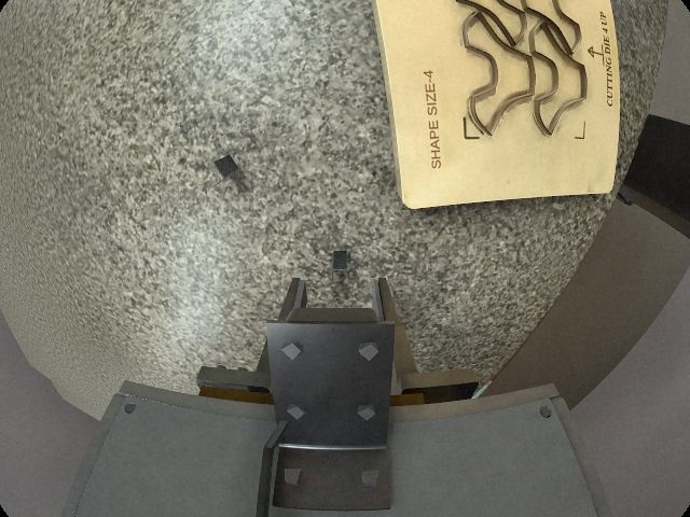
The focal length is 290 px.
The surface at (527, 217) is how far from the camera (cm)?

18.6 cm

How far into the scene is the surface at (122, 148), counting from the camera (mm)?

160 mm

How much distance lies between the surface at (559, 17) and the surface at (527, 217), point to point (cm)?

14.4 cm

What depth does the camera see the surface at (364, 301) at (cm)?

22.4 cm

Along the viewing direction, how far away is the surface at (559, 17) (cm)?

9.7 cm

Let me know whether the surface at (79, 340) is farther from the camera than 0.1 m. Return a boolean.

true

